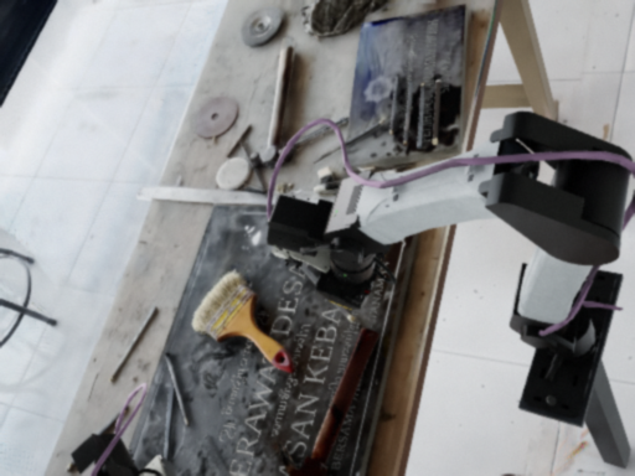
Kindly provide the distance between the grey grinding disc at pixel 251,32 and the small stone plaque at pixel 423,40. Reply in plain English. The estimated distance from the small stone plaque at pixel 423,40 to the grey grinding disc at pixel 251,32 is 41 cm.
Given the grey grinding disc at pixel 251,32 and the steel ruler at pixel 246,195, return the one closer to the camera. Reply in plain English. Depth-wise, of the grey grinding disc at pixel 251,32 and the steel ruler at pixel 246,195, the nearer is the steel ruler.
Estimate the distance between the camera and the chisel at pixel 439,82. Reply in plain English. The camera sees the chisel at pixel 439,82 at a depth of 125 cm.
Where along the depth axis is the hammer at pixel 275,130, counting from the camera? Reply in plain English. Measured from the camera, the hammer at pixel 275,130 is 136 cm away.
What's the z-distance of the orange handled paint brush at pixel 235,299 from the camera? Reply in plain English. From the viewpoint of this photo, the orange handled paint brush at pixel 235,299 is 120 cm away.
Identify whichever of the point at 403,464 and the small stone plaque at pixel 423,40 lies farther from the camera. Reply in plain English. Ranking the point at 403,464 and the small stone plaque at pixel 423,40 by depth, the farther comes out as the small stone plaque at pixel 423,40.
